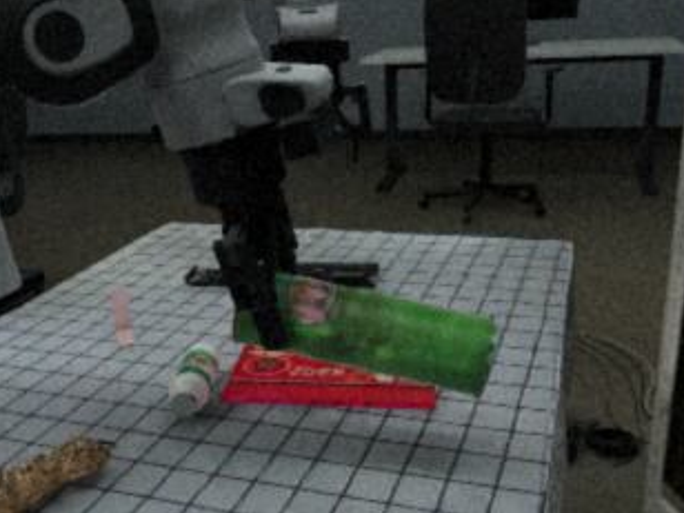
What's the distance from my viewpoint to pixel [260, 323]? approximately 64.3 cm
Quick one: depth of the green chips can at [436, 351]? approximately 65.0 cm
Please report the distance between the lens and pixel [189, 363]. approximately 82.7 cm
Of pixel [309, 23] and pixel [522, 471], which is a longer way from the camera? pixel [309, 23]
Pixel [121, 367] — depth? approximately 91.3 cm
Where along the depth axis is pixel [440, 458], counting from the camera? approximately 71.6 cm
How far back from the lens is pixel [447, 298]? approximately 108.7 cm
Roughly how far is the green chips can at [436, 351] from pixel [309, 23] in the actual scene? approximately 46.7 cm
